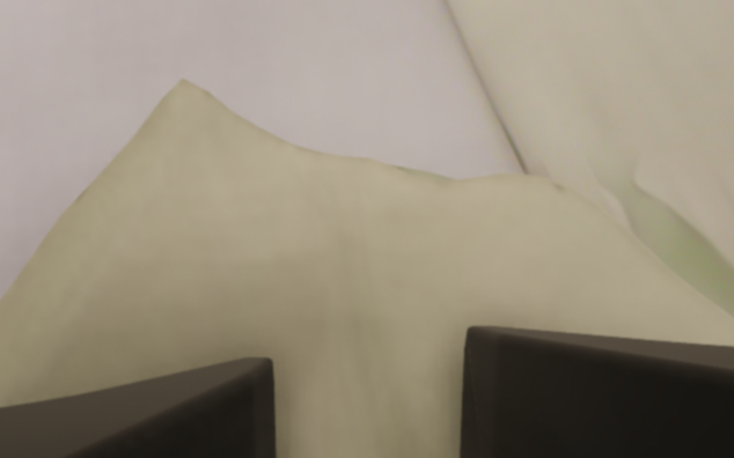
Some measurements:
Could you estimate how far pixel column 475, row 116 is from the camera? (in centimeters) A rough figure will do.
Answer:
40 cm
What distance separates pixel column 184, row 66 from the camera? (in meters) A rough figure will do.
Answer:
0.39 m
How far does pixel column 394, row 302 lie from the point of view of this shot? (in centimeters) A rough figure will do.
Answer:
10 cm
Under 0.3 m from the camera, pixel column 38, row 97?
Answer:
no
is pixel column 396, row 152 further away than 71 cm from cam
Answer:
no
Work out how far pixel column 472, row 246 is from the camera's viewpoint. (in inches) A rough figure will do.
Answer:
4 in
